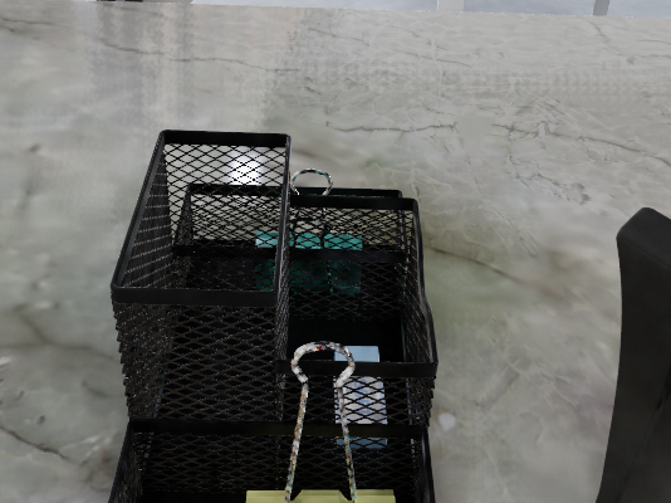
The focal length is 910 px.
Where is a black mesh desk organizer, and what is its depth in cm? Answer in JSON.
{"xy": [234, 372], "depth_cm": 38.6}
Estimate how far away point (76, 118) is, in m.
0.57
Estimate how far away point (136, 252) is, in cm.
31.5
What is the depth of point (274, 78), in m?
0.62
